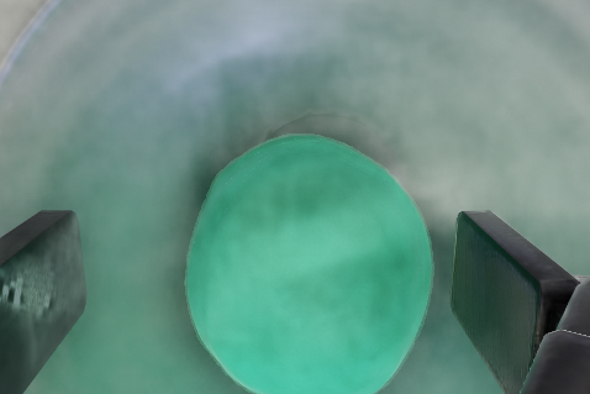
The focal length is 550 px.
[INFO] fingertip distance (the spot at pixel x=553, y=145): 7.2 cm
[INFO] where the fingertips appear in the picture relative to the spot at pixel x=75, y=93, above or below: below
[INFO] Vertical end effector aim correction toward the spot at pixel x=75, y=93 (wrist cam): up
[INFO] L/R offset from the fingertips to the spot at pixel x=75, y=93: left: 4.1 cm
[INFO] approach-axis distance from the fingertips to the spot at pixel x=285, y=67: 3.6 cm
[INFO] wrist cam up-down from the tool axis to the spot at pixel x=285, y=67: up: 3.5 cm
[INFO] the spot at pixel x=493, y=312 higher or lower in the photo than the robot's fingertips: lower
